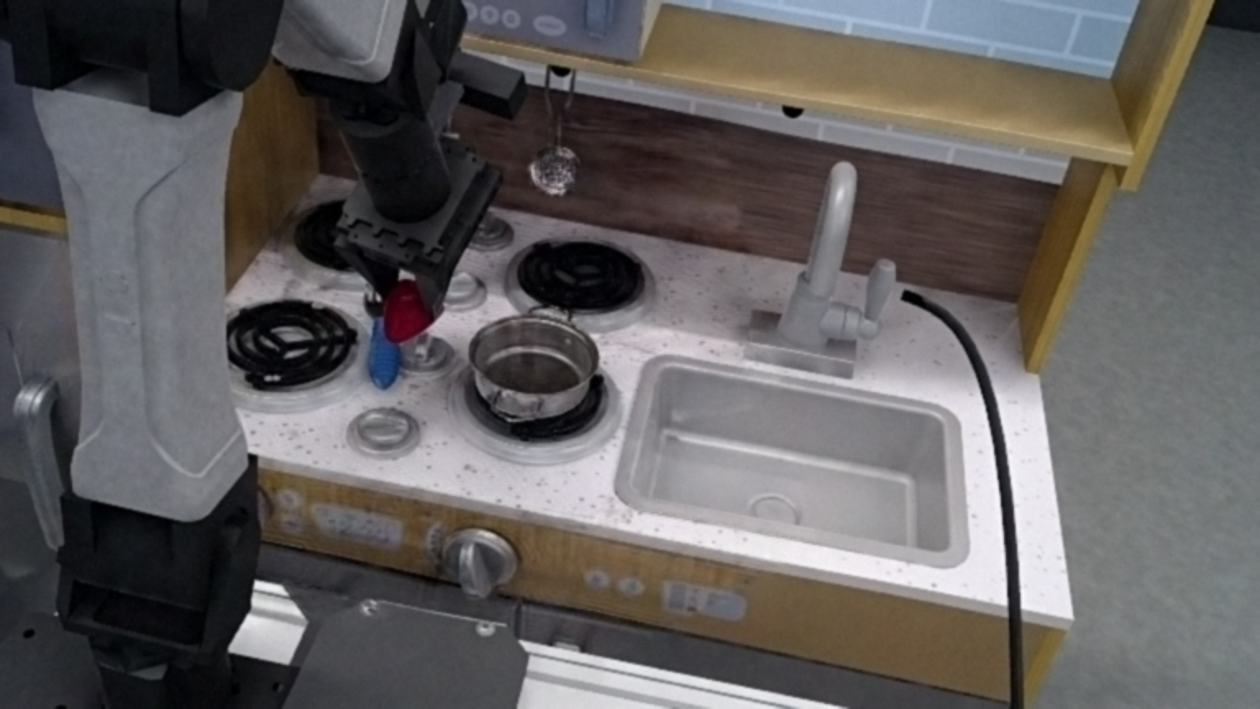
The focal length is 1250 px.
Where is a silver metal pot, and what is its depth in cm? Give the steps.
Position in the image: (527, 356)
Opposite edges: (477, 385), (594, 343)
Span in the image = sqrt((594 - 477)^2 + (385 - 343)^2) = 124 px
Real span: about 9.8 cm
Distance = focal length * real span / span in the image = 1250 * 9.8 / 124 = 98.8 cm
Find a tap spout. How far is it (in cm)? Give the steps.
Position in the image: (829, 261)
Opposite edges: (817, 295), (847, 162)
Span in the image = sqrt((847 - 817)^2 + (295 - 162)^2) = 136 px
Real span: about 10.1 cm
Distance = focal length * real span / span in the image = 1250 * 10.1 / 136 = 92.8 cm
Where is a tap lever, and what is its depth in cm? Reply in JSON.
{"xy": [881, 273], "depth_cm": 100.0}
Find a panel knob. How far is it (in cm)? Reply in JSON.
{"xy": [488, 558], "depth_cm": 91.1}
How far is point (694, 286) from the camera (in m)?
1.127
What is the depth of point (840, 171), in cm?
91.7
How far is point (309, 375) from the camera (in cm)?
94.7
